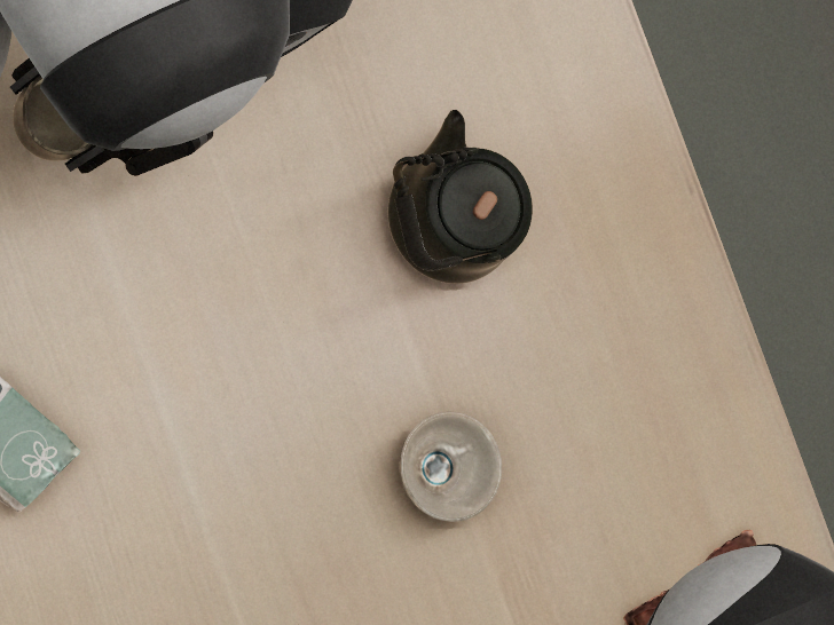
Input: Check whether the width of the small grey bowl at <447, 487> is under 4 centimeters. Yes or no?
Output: no
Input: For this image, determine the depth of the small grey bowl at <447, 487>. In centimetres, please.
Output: 178 centimeters
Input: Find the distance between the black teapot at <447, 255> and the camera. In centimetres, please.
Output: 175 centimeters
